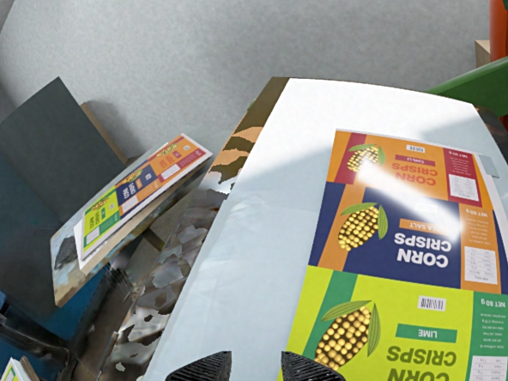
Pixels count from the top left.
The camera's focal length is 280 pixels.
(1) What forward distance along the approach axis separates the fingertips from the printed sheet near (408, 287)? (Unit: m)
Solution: 0.125 meters
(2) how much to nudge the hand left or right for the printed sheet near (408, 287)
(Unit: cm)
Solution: 17.7 centimeters to the right
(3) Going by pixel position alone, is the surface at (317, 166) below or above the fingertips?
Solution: Above
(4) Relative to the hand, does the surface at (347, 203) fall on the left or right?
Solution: Right
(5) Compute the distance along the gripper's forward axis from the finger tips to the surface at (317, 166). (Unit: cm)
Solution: 29.8 centimeters
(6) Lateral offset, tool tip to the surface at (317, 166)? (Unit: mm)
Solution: 96 millimeters to the right
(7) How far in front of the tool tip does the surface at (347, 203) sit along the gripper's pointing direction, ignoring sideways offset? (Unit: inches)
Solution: 8.9 inches
